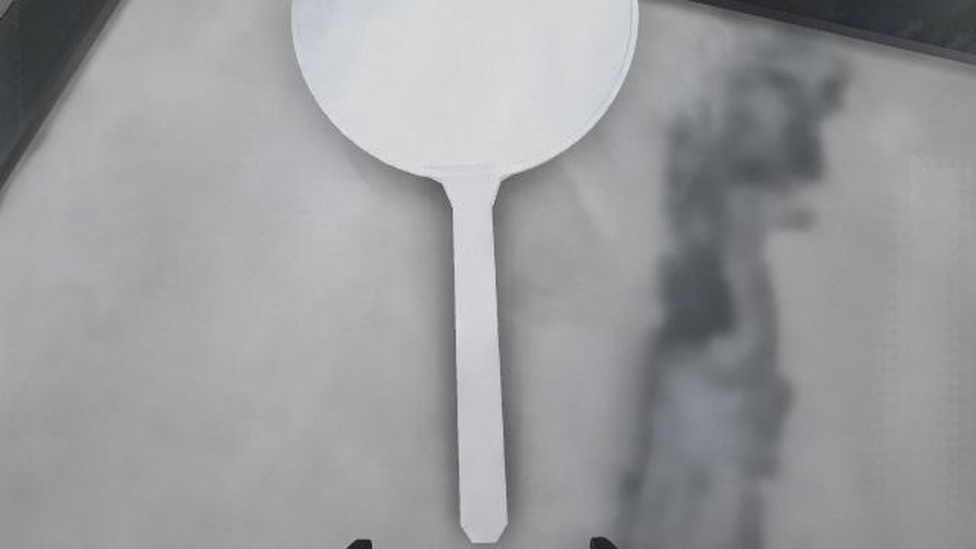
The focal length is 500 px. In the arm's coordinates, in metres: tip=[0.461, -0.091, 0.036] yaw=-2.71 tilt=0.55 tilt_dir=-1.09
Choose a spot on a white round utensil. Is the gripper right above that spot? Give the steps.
White round utensil: pixel (433, 109)
Where the gripper would land: (486, 514)
Error right in the image ~ -0.019 m
Error up in the image ~ 0.139 m
Image right, in the arm's axes = (cos(yaw), sin(yaw)) = (cos(-2.71), sin(-2.71)) = (-0.908, -0.418)
Image up, in the arm's axes = (-sin(yaw), cos(yaw)) = (0.418, -0.908)
Move = error right * image right + error up * image up = -0.019 * (-0.908, -0.418) + 0.139 * (0.418, -0.908) = (0.075, -0.118) m
New position = tip + move = (0.461, -0.091) + (0.075, -0.118) = (0.536, -0.209) m
Length of the move = sqrt(0.075**2 + (-0.118)**2) = 0.140 m
Lined up (within 0.02 m)? 0.140 >= 0.02, so no
